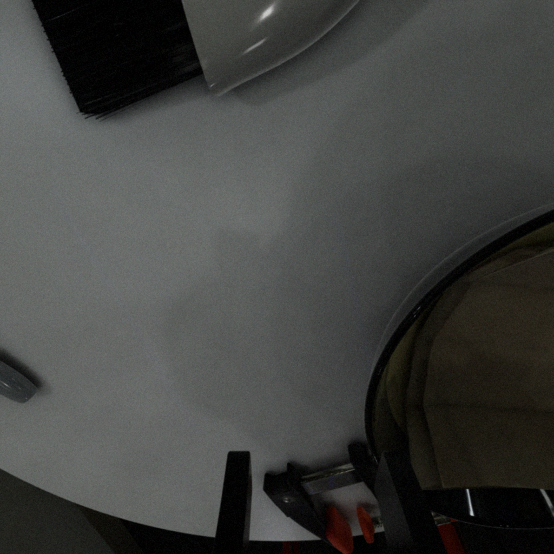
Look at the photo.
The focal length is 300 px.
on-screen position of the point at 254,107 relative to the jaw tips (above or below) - above
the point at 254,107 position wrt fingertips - 24 millimetres left, 113 millimetres up, 98 millimetres forward
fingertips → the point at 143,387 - 163 millimetres
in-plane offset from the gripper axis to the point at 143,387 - 112 millimetres left, 67 millimetres down
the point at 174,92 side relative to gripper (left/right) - left
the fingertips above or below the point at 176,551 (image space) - above
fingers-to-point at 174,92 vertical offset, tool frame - 119 millimetres up
